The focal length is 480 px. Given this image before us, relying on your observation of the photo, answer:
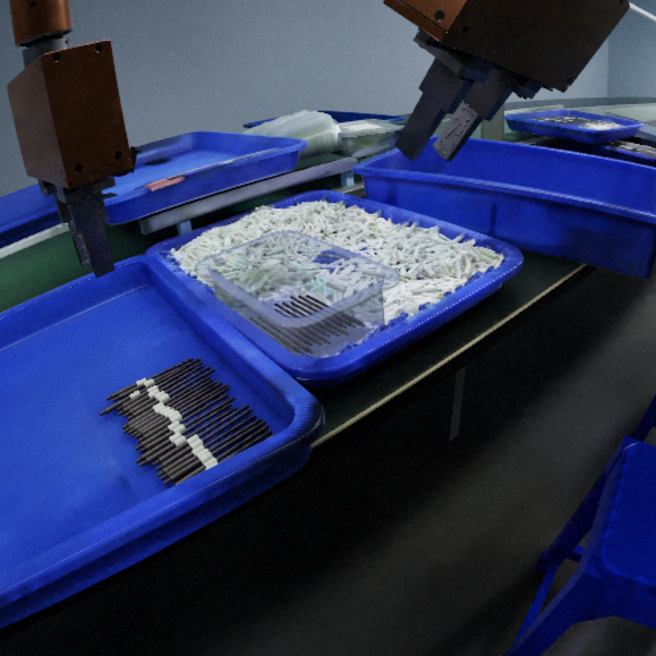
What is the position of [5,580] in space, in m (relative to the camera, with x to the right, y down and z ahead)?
(-0.181, 0.140, 0.200)

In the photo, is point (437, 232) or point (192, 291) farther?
point (437, 232)

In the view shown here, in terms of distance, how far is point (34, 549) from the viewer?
0.260m

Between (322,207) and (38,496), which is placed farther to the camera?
(322,207)

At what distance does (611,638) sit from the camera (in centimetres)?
75.4

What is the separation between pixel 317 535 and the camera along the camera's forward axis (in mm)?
1113

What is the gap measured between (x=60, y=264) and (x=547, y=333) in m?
1.682

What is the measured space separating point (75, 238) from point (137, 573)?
101.0 cm

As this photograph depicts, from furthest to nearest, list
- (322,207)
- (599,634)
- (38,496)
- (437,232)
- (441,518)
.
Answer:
(441,518)
(599,634)
(322,207)
(437,232)
(38,496)

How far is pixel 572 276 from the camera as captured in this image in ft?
1.760

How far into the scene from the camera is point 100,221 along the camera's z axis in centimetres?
31.6

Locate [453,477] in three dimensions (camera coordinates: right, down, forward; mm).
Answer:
(339, 404, 1225)

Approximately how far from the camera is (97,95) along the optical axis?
23.5 cm

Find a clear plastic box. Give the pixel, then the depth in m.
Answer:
(248, 275), 0.490 m

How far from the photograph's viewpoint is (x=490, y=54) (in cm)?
20.1

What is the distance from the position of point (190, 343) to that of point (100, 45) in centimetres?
29.5

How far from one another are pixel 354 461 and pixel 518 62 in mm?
1214

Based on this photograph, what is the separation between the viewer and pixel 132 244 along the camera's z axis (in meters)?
0.691

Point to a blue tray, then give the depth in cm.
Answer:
(293,363), 36.0 cm
